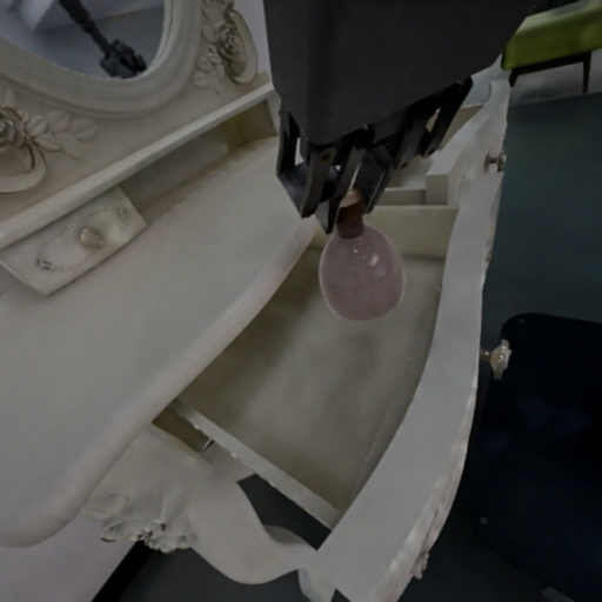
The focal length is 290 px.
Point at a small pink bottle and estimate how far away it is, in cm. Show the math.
Location: (370, 272)
Edges: (348, 223), (372, 319)
Span in pixels = √((372 - 348)² + (319 - 223)²) = 99 px
Real span ≈ 8.6 cm
Distance from the camera = focal length · real span / span in pixels = 290 · 8.6 / 99 = 25.2 cm
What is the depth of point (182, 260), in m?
0.347
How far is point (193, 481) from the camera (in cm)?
28.5
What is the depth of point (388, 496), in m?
0.145
